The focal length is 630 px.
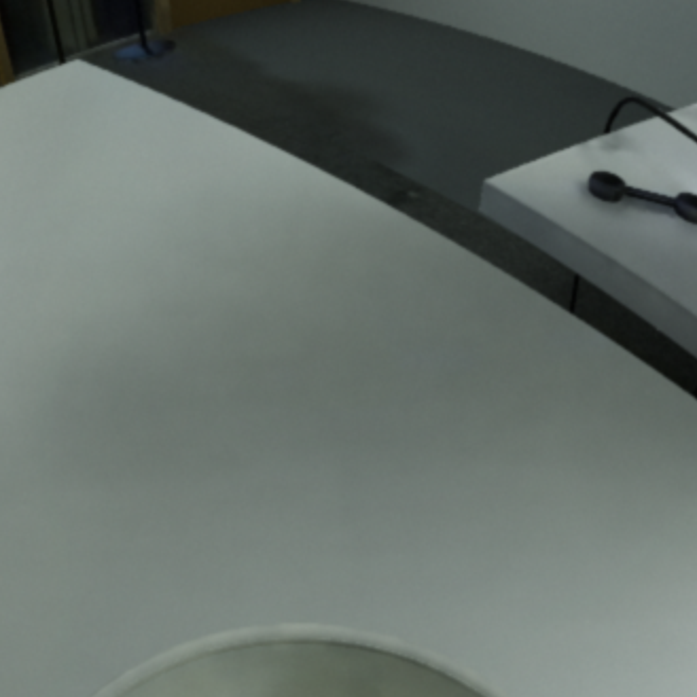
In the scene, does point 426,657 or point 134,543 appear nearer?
point 426,657

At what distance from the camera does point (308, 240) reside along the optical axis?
14.83 inches

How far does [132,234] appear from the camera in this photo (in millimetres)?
384

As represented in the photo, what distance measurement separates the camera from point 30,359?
0.30 metres

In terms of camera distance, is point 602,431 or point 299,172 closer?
point 602,431

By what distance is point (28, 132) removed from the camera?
52.6cm

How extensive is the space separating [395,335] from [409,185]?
5.538 ft

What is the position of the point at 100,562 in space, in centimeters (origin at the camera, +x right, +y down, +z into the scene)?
(-9.6, 8.2, 22.0)

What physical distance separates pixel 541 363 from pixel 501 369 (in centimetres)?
2.2

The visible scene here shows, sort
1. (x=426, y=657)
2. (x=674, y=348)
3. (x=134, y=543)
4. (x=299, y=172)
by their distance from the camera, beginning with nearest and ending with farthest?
(x=426, y=657) → (x=134, y=543) → (x=299, y=172) → (x=674, y=348)

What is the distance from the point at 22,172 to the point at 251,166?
0.20 m

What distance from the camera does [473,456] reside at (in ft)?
0.86

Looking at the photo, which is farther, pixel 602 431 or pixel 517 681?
pixel 602 431

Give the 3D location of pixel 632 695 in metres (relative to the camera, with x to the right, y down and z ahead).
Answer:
(0.103, 0.120, 0.184)

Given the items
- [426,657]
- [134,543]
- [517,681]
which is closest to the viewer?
[426,657]

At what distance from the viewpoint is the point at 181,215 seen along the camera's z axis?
400 mm

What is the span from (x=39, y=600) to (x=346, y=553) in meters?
0.12

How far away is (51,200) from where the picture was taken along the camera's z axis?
0.42m

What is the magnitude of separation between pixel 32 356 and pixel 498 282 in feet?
0.85

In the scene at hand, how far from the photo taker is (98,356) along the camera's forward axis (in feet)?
0.99

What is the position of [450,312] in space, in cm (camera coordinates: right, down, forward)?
(5.4, -1.9, 33.0)

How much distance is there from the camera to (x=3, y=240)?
0.39 metres

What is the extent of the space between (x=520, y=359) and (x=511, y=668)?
156 mm
